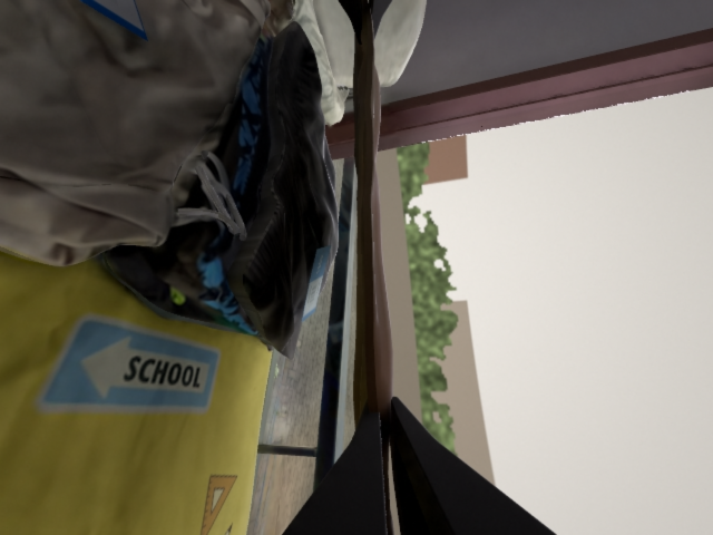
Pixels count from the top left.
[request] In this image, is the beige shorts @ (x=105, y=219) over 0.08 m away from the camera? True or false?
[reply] True
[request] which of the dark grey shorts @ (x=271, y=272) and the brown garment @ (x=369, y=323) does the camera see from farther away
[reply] The dark grey shorts
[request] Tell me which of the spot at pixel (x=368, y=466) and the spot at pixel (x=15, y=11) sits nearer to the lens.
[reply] The spot at pixel (x=368, y=466)
